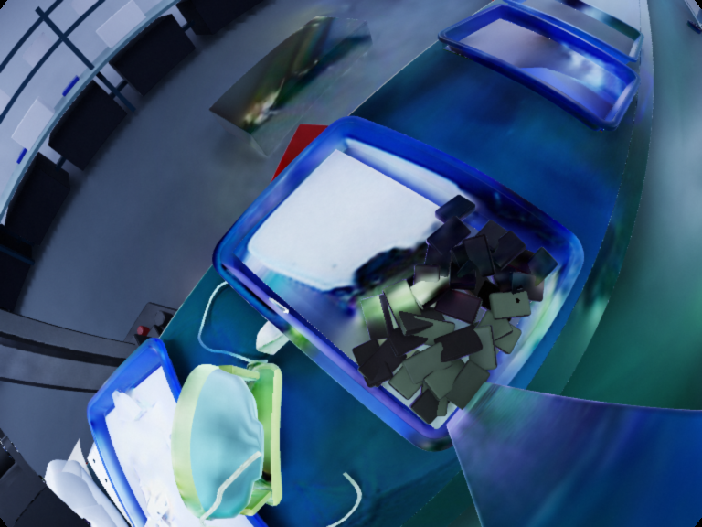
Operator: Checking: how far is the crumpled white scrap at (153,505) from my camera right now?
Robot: 10.0 in
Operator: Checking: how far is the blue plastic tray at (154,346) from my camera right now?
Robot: 12.4 in
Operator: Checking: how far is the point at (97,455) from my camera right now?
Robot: 12.8 in
